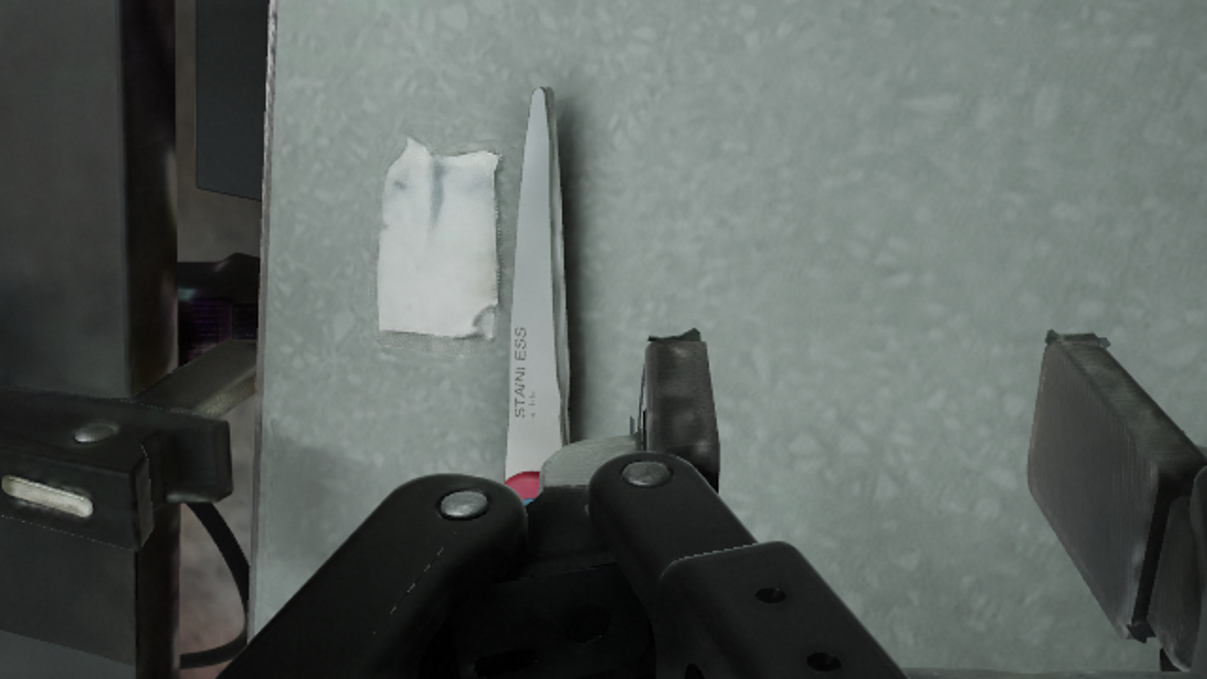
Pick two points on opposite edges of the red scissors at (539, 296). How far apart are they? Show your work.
Actual size ~ 1.1 cm
Edges: (511, 295), (565, 297)
Apparent size = sqrt((565 - 511)**2 + (297 - 295)**2) = 54 px
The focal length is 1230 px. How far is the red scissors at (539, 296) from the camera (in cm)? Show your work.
Depth = focal length * actual size / apparent size = 1230 * 1.1 / 54 = 25.1 cm
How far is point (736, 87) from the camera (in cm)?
22.5
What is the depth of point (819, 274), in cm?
23.4
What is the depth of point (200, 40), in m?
0.98
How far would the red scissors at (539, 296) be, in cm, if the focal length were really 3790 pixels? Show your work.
Depth = focal length * actual size / apparent size = 3790 * 1.1 / 54 = 77.2 cm
